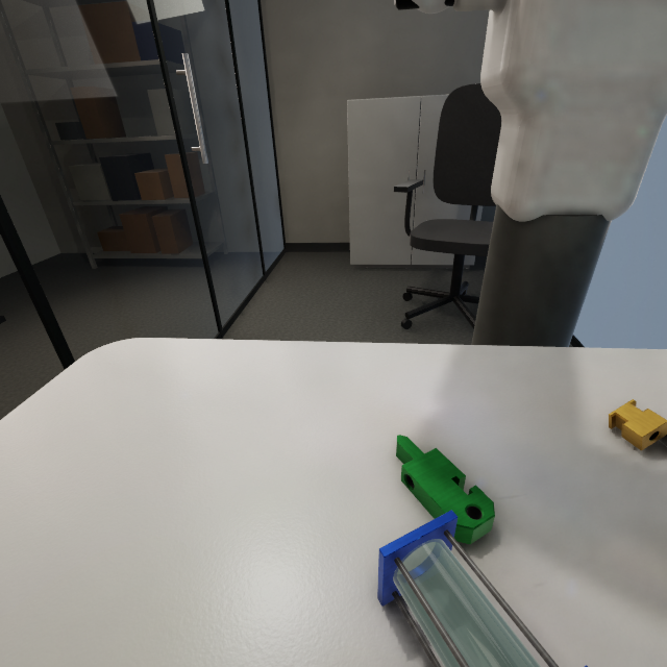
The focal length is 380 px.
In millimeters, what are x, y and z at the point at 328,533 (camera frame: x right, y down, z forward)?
(-3, 128, 241)

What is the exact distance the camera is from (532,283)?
1.978 ft

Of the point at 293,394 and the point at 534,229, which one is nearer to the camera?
the point at 293,394

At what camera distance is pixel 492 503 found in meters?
0.236

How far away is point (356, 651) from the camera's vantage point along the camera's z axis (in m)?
0.186

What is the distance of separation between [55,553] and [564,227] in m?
0.669

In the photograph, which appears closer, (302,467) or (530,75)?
(302,467)

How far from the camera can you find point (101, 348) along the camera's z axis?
18.19 inches

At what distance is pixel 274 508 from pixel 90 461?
0.163 meters

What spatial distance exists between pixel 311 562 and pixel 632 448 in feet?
0.849

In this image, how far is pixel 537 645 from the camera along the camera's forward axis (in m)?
0.153

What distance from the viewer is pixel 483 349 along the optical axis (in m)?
0.424

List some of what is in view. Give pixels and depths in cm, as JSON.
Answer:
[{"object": "green block", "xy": [441, 479], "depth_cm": 25.4}, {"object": "cylinder", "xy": [467, 640], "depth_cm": 15.7}]

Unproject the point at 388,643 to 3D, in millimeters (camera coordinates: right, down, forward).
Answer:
(28, 156, 189)

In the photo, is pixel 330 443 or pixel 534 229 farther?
pixel 534 229

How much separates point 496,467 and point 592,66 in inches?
18.89

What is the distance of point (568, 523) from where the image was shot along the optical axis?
0.240 m

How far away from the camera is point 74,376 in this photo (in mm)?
410
